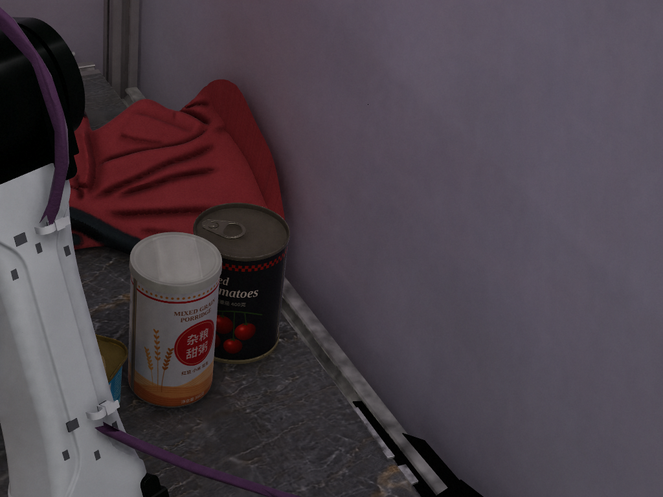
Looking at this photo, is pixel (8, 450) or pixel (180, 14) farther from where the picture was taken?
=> pixel (180, 14)
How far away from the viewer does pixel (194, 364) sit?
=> 105 centimeters
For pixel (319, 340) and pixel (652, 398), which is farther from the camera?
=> pixel (319, 340)
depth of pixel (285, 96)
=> 123 centimeters
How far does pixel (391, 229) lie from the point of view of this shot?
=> 111 centimeters
